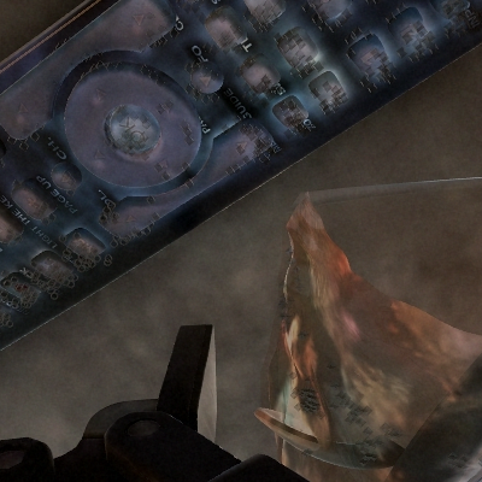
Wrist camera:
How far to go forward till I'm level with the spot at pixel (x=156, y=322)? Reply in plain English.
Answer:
Estimated 22 mm.
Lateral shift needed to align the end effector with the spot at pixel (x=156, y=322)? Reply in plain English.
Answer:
Should be 61 mm to the left.
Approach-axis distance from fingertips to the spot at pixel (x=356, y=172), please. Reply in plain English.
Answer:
11 mm along the approach axis.
